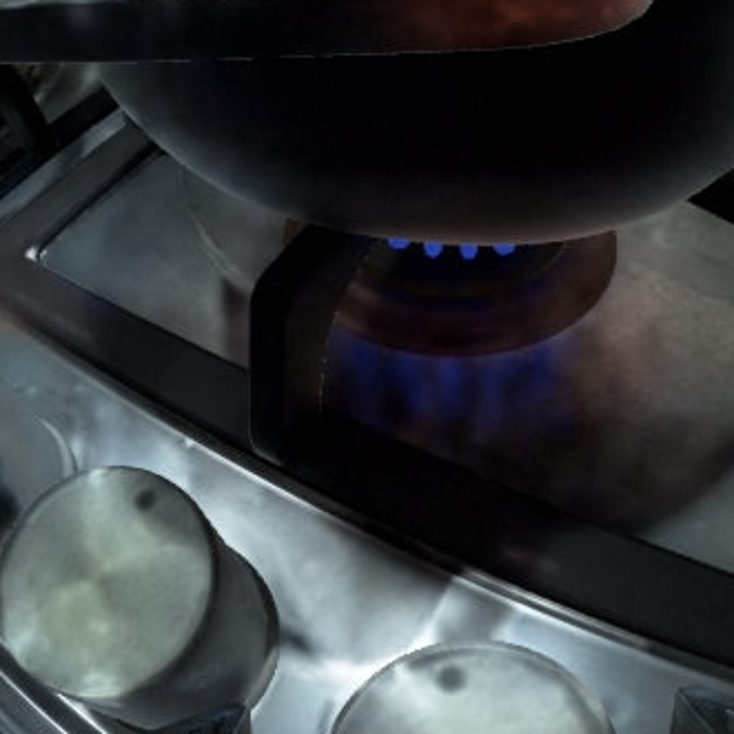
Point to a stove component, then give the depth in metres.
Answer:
[690,606], 0.108 metres

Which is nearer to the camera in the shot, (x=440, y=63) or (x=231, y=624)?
(x=440, y=63)

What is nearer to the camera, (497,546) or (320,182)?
(320,182)

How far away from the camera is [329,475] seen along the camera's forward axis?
13.2cm

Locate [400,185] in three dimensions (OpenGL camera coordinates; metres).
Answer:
(0.004, 0.024, -0.084)

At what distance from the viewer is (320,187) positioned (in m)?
0.090

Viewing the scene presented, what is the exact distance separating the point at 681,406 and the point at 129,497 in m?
0.120

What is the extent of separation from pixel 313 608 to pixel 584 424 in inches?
2.80

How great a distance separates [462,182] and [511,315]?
3.16 inches

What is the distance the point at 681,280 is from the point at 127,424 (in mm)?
149

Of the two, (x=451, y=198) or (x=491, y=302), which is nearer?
(x=451, y=198)

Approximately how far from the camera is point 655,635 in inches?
4.18

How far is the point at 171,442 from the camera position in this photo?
0.476 ft

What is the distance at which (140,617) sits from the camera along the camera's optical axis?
8.4 centimetres

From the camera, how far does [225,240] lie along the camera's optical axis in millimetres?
187

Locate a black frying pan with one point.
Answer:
(222, 5)

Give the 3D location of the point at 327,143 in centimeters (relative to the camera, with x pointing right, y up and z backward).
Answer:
(-0.5, 2.8, -7.9)

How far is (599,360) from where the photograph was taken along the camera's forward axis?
15.2 centimetres

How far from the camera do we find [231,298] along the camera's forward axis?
17.3 cm
